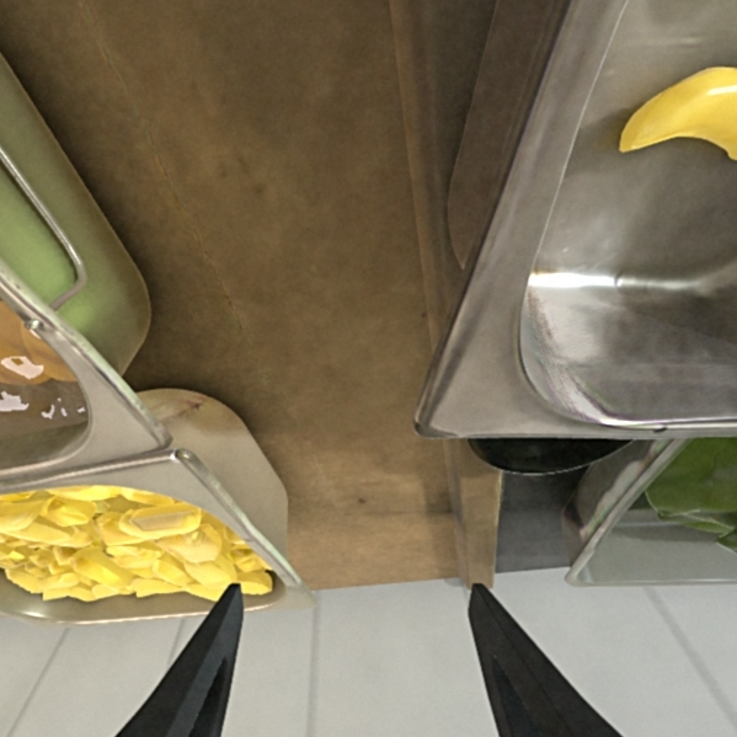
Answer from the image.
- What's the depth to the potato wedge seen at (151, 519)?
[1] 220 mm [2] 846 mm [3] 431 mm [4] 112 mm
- [1]
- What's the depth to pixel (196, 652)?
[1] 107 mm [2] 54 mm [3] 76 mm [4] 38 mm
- [3]
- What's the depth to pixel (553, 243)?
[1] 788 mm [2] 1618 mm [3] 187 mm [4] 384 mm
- [3]
